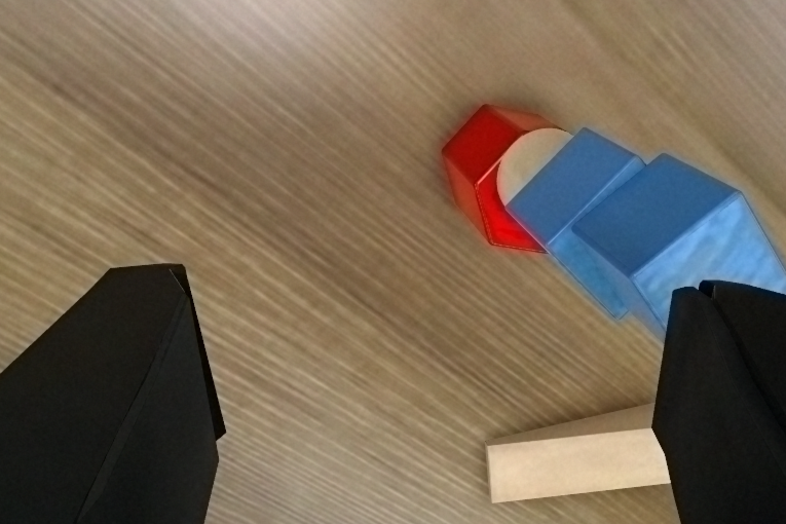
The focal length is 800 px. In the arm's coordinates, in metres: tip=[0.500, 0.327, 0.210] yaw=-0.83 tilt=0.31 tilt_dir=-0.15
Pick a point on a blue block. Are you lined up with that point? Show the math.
Blue block: at (610, 166)
Going straight down, the gripper lands at: (301, 77)
Error right in the image ≈ 0.061 m
Error up in the image ≈ -0.006 m
Image right, in the arm's axes = (cos(yaw), sin(yaw)) = (cos(-0.83), sin(-0.83)) = (0.675, -0.738)
Image up, in the arm's axes = (-sin(yaw), cos(yaw)) = (0.738, 0.675)
Move = error right × image right + error up × image up = 0.061 × (0.675, -0.738) + (-0.006) × (0.738, 0.675) = (0.037, -0.049) m
New position = tip + move = (0.500, 0.327) + (0.037, -0.049) = (0.537, 0.278) m
Length of the move = √(0.037² + (-0.049)²) = 0.061 m
Lined up (within 0.02 m)? 0.061 ≥ 0.02, so no
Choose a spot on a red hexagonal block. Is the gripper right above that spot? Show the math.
Red hexagonal block: at (475, 151)
Going straight down, the gripper lands at: (301, 77)
Error right in the image ≈ 0.051 m
Error up in the image ≈ -0.022 m
Image right, in the arm's axes = (cos(yaw), sin(yaw)) = (cos(-0.83), sin(-0.83)) = (0.675, -0.738)
Image up, in the arm's axes = (-sin(yaw), cos(yaw)) = (0.738, 0.675)
Move = error right × image right + error up × image up = 0.051 × (0.675, -0.738) + (-0.022) × (0.738, 0.675) = (0.018, -0.052) m
New position = tip + move = (0.500, 0.327) + (0.018, -0.052) = (0.518, 0.275) m
Length of the move = √(0.018² + (-0.052)²) = 0.055 m
Lined up (within 0.02 m)? 0.055 ≥ 0.02, so no
